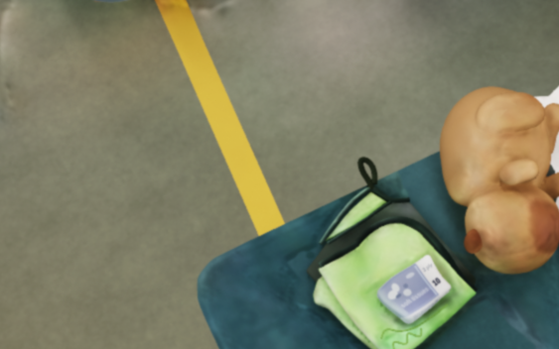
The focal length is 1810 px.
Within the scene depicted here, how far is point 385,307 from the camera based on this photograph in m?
2.080

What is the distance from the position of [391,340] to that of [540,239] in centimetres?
20.5

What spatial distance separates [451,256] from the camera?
210.8 centimetres

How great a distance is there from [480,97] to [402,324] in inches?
10.79

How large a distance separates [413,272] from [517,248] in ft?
0.418

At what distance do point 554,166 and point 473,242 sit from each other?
6.79 inches

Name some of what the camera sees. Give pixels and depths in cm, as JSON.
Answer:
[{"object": "green cloth pouch", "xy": [389, 229], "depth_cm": 211.1}, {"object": "brown plush animal", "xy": [501, 222], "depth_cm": 202.0}]

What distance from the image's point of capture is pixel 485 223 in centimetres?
202.9

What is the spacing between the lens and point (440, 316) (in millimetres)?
2071

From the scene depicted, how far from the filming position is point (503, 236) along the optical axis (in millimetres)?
2020

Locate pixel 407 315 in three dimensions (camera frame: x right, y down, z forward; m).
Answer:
(0.145, 0.160, 2.051)

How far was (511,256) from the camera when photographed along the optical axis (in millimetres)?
2030

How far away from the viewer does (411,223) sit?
2110 mm

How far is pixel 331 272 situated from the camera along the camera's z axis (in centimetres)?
207.5

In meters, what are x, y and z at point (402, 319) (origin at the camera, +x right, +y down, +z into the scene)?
(0.140, 0.166, 2.064)
